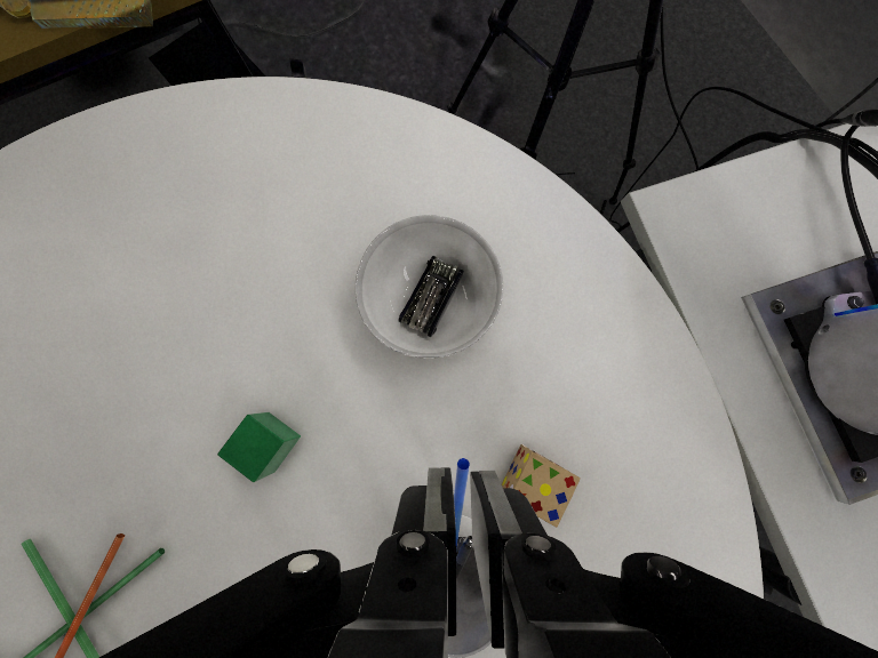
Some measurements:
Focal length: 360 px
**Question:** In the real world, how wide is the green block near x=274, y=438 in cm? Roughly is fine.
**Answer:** 6 cm

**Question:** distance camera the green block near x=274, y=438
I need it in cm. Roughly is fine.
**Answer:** 37 cm

